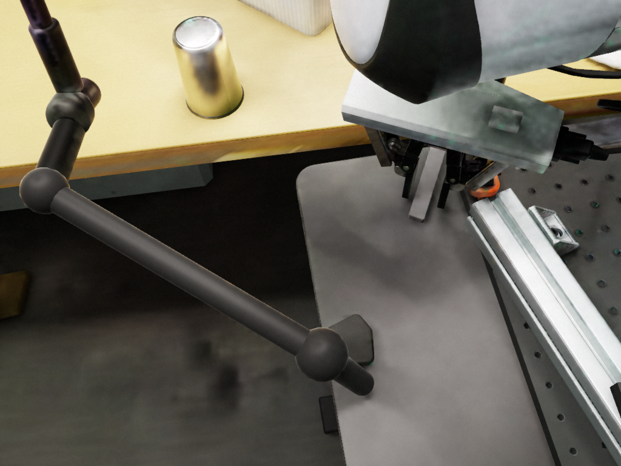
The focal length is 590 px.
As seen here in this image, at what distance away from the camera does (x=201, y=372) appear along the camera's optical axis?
124.9 cm

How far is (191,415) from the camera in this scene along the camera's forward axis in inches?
47.52

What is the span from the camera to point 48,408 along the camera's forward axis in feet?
4.03

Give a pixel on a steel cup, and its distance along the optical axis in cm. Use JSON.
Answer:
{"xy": [218, 90], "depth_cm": 60.4}

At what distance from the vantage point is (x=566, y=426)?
1.491 ft

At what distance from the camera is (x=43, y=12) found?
0.39m

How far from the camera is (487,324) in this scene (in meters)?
0.51

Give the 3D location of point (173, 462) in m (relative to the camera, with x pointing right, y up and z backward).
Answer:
(-0.272, -0.456, -1.165)

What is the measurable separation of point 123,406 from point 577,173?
1.01 m

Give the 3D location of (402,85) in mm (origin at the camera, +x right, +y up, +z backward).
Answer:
(42, 66, -264)

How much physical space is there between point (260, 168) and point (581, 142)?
1.18 meters

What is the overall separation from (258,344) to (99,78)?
745 millimetres

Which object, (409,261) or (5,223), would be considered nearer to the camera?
(409,261)

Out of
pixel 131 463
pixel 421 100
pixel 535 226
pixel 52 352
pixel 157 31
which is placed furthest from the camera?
pixel 52 352

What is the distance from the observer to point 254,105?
2.103 feet

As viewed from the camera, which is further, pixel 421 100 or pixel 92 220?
pixel 92 220

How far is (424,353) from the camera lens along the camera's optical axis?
1.638ft

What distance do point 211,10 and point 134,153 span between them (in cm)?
22.2

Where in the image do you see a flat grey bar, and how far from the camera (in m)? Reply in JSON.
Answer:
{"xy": [419, 202], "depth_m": 0.560}
